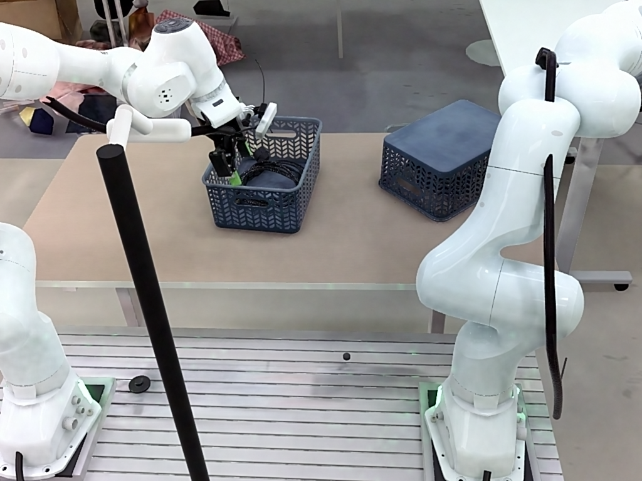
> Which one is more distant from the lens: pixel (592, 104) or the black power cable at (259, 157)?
It would be the black power cable at (259, 157).
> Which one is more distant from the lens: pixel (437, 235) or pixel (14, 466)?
It would be pixel (437, 235).
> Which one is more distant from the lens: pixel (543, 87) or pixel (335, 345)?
It would be pixel (335, 345).
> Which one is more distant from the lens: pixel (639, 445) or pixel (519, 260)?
It would be pixel (639, 445).
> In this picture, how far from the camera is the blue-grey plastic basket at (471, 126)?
It's about 1.63 metres away.
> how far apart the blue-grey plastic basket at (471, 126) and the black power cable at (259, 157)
approx 0.52 metres
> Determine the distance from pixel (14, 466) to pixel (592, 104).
Roughly 1.16 metres.
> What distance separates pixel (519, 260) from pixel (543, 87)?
Straight line: 0.48 metres.
